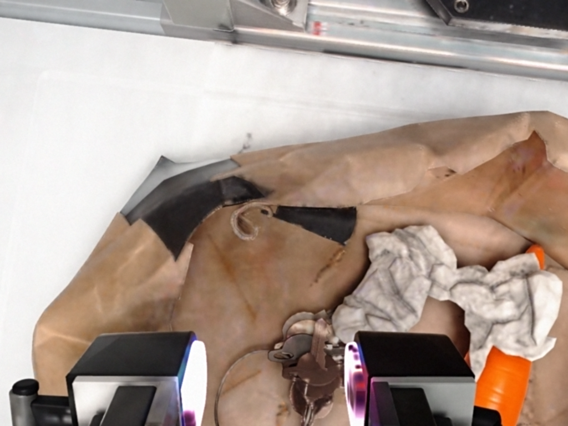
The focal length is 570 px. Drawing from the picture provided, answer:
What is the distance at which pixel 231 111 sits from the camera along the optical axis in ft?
0.956

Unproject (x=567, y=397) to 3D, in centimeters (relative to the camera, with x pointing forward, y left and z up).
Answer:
(27.1, -13.5, -8.8)

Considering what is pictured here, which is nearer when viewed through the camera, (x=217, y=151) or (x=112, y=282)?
(x=112, y=282)

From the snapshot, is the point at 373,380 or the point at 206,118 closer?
the point at 373,380

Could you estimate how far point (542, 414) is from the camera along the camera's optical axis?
271 millimetres

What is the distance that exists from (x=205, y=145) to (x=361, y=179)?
116 millimetres

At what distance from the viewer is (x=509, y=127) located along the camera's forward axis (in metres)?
0.202

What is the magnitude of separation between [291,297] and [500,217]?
0.107 metres

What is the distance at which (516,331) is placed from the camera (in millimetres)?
242

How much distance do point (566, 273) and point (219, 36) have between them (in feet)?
0.681

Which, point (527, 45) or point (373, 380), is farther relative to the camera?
point (527, 45)

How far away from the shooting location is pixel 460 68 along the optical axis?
291 millimetres

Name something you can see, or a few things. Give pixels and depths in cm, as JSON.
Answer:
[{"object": "crumpled white paper", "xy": [402, 260], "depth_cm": 26.4}]

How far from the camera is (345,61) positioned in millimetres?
293

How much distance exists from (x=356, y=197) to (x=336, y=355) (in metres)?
0.101

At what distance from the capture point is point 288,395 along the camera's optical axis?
0.894ft

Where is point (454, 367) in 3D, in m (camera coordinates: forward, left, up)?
(0.140, -0.042, -0.038)

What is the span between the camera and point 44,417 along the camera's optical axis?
5.63 inches
